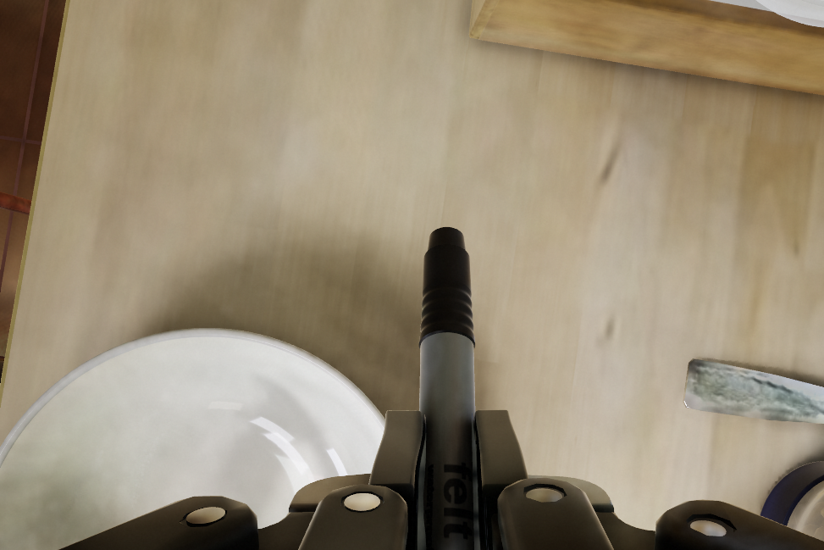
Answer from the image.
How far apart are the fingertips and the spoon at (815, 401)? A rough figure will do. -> 23 cm
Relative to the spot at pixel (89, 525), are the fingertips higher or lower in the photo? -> higher
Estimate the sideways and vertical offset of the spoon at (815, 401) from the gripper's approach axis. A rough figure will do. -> 16 cm right, 4 cm down
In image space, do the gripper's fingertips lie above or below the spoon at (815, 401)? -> below
